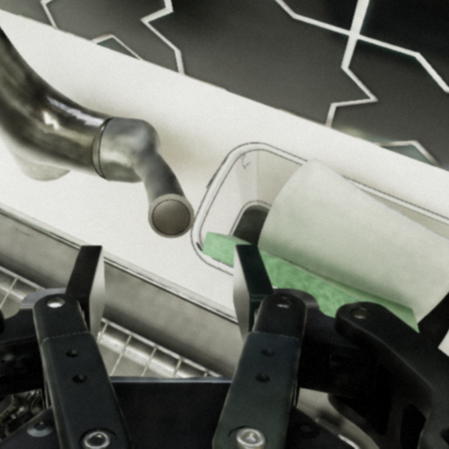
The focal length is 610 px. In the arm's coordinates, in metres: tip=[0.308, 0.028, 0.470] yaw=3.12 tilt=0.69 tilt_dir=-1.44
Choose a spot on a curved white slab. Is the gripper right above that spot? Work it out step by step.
Curved white slab: pixel (421, 262)
Going straight down, the gripper lands at: (219, 362)
Offset right in the picture ≈ 0.115 m
Offset up in the picture ≈ 0.026 m
Picture right, in the arm's axes = (cos(yaw), sin(yaw)) = (cos(3.12), sin(3.12)) = (-1.000, 0.022)
Picture up, in the arm's axes = (-sin(yaw), cos(yaw)) = (-0.022, -1.000)
Move = offset right * picture right + offset up * picture up = 0.115 * (-1.000, 0.022) + 0.026 * (-0.022, -1.000) = (-0.116, -0.023) m
Target = tip + move = (0.308, 0.028) + (-0.116, -0.023) = (0.192, 0.005) m
Length of the move = sqrt((-0.116)^2 + (-0.023)^2) = 0.118 m
Lined up (within 0.02 m)? 0.118 >= 0.02, so no
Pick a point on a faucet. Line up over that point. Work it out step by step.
Faucet: pixel (26, 102)
Going straight down, the gripper lands at: (219, 362)
Offset right in the picture ≈ -0.089 m
Offset up in the picture ≈ 0.116 m
Picture right, in the arm's axes = (cos(yaw), sin(yaw)) = (cos(3.12), sin(3.12)) = (-1.000, 0.022)
Picture up, in the arm's axes = (-sin(yaw), cos(yaw)) = (-0.022, -1.000)
Move = offset right * picture right + offset up * picture up = -0.089 * (-1.000, 0.022) + 0.116 * (-0.022, -1.000) = (0.086, -0.118) m
Target = tip + move = (0.308, 0.028) + (0.086, -0.118) = (0.394, -0.090) m
Length of the move = sqrt(0.086^2 + (-0.118)^2) = 0.146 m
Lined up before the move (within 0.02 m)? 0.146 >= 0.02, so no
